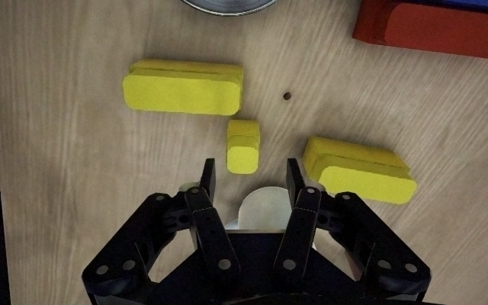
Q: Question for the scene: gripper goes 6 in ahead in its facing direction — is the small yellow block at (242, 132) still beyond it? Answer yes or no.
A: No.
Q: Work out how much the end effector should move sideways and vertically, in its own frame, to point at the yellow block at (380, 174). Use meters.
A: It's 0.118 m to the right and 0.030 m down in the gripper's frame.
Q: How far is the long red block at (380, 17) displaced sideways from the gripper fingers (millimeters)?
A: Something like 96 mm to the right.
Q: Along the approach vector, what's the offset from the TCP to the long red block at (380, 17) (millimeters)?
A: 54 mm forward.
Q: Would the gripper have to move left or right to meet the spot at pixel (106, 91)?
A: From what I can see, left.
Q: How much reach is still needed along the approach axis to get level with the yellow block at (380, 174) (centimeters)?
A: Close to 3.9 cm.
